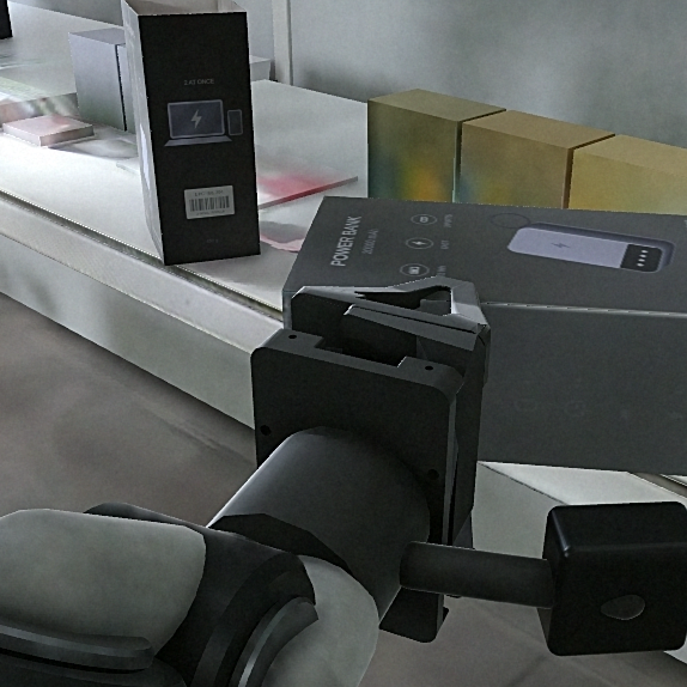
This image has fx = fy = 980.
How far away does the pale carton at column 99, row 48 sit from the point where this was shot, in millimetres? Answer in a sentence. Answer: The depth of the pale carton at column 99, row 48 is 1059 millimetres.
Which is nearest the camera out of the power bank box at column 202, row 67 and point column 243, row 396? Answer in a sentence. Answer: In the comparison between the power bank box at column 202, row 67 and point column 243, row 396, the closer to the camera is the power bank box at column 202, row 67.
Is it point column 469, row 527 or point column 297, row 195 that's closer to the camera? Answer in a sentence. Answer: Between point column 469, row 527 and point column 297, row 195, the one more in the foreground is point column 469, row 527.
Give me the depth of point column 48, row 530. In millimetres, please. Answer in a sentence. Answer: The depth of point column 48, row 530 is 169 millimetres.
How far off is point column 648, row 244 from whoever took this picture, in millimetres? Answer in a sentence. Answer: The depth of point column 648, row 244 is 400 millimetres.
